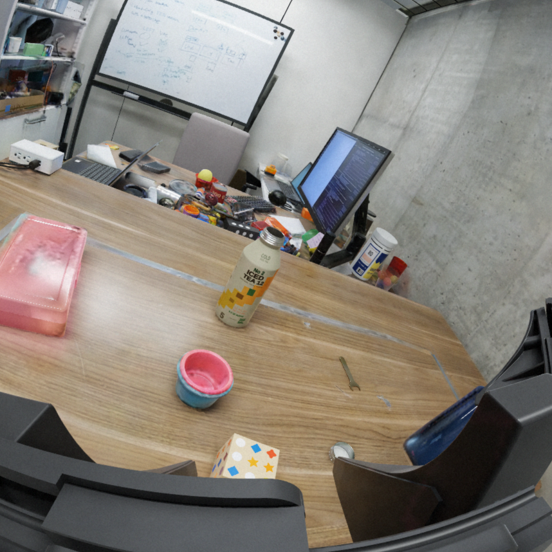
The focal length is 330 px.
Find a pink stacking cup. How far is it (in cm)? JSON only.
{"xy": [210, 369], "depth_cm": 42.6}
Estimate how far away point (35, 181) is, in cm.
65.5
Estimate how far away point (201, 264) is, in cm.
68.3
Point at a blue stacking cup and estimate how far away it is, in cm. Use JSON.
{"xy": [193, 398], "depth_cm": 37.3}
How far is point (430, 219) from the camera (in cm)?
130.4
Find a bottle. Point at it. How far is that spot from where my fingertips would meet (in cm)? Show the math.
Where the fingertips would meet: pixel (265, 468), depth ≈ 12.9 cm
Bottle: pixel (249, 278), depth ≈ 51.1 cm
Forward = object depth - fingertip depth = 51.1 - 12.9 = 38.2 cm
Right of the fingertips ≈ -1.2 cm
Down from the fingertips ≈ -5.3 cm
Distance = sqrt(forward^2 + right^2 + down^2) = sqrt(38.2^2 + (-1.2)^2 + (-5.3)^2) = 38.6 cm
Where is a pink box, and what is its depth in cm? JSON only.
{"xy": [38, 286], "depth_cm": 36.3}
